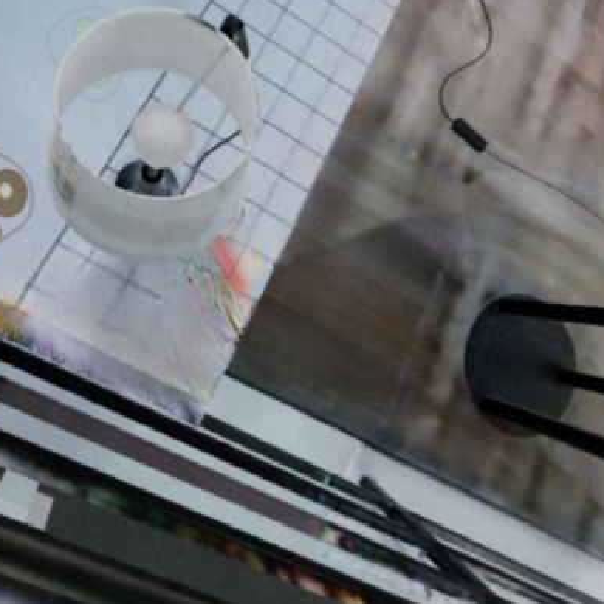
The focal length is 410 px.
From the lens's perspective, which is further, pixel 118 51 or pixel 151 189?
pixel 151 189

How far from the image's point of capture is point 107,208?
0.892 ft

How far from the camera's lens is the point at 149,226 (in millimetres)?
301

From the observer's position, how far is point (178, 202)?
0.858 ft

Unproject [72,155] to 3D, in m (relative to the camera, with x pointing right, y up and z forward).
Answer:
(-0.154, 0.115, 0.225)

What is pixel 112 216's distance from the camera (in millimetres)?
284

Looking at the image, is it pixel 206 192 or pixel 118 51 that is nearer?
pixel 206 192

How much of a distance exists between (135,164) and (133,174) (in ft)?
0.106

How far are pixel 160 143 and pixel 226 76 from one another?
10.3cm

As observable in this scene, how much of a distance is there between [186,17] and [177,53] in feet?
0.306

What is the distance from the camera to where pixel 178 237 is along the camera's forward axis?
347mm

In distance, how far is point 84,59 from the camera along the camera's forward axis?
0.258 meters

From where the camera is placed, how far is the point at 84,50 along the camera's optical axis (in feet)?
0.781

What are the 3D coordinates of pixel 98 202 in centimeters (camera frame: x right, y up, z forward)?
(-15.4, 9.5, 26.7)

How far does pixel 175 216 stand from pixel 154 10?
0.152 meters

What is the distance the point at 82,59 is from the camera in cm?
25.5
